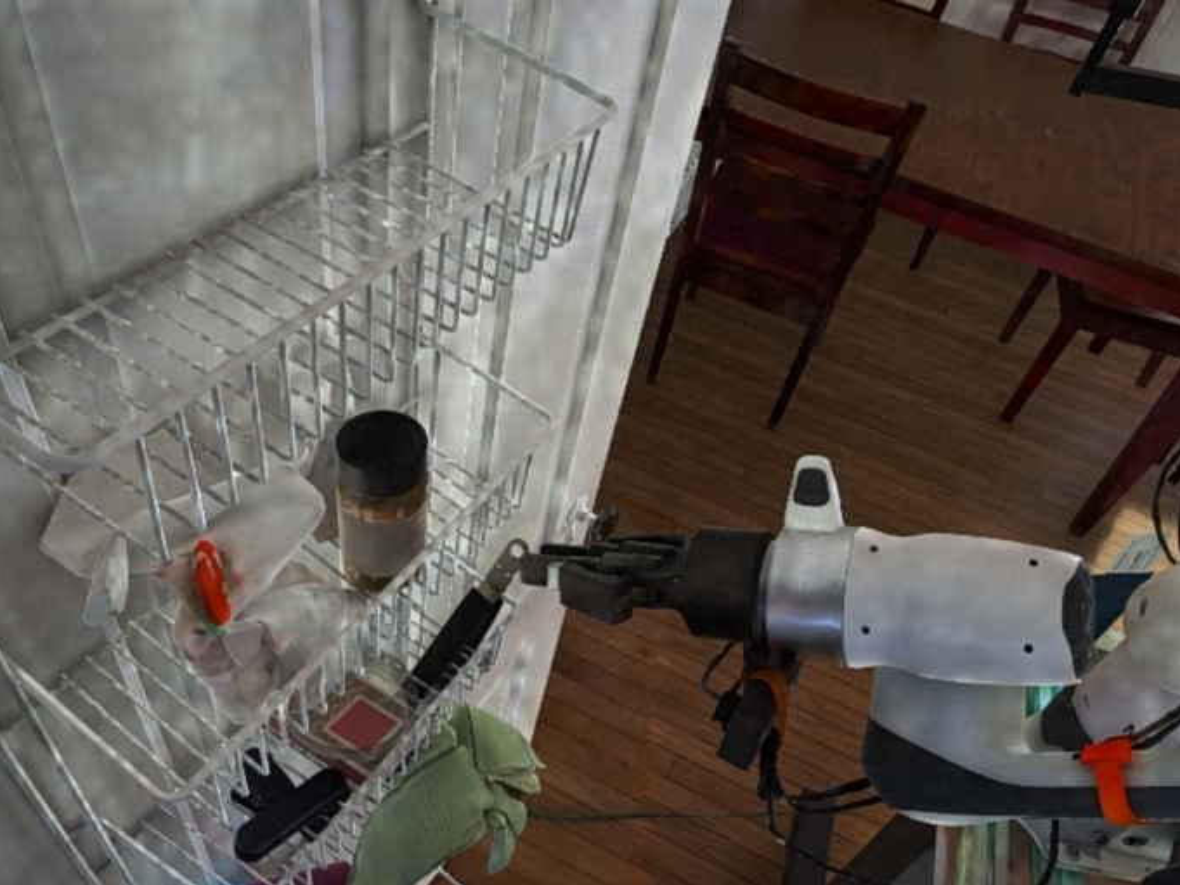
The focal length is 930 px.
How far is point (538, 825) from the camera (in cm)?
174.6
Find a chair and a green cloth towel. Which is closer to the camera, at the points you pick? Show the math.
Chair: pixel (799, 246), depth ≈ 236.7 cm
Green cloth towel: pixel (451, 802), depth ≈ 84.2 cm
Compare the depths: 84.2 < 236.7
Closer to the camera: green cloth towel
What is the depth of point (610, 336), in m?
0.949
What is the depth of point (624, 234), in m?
0.833
